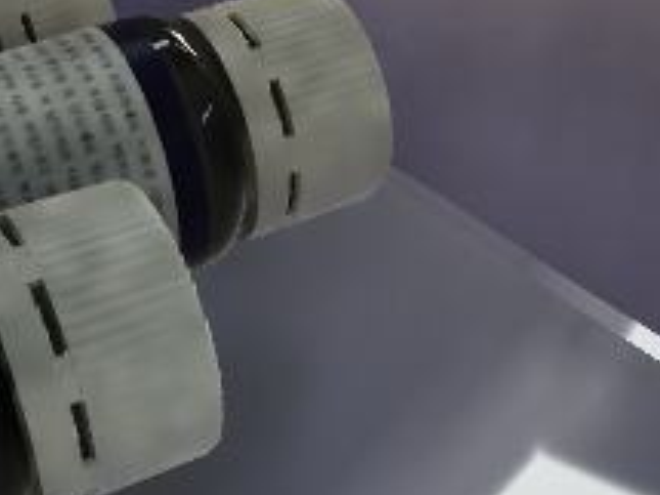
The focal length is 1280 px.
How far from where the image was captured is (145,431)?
0.084 m

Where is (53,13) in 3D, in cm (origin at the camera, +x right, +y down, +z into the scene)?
(-2.8, -2.4, 12.8)

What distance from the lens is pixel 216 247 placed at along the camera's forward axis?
111 mm

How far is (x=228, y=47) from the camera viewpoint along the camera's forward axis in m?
0.109

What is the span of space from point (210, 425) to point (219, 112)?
30mm

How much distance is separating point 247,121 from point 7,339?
1.37 inches

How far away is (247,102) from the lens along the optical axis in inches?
4.22

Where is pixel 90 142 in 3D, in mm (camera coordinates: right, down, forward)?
(-19, -8, 101)

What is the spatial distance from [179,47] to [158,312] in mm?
31

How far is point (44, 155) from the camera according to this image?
0.326 feet

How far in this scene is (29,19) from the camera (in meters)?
0.127

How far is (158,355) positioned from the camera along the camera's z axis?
0.273ft

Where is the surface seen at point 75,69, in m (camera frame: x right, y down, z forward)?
(-0.021, -0.015, 0.103)

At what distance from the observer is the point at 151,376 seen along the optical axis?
8.3 cm

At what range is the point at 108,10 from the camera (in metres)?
0.132
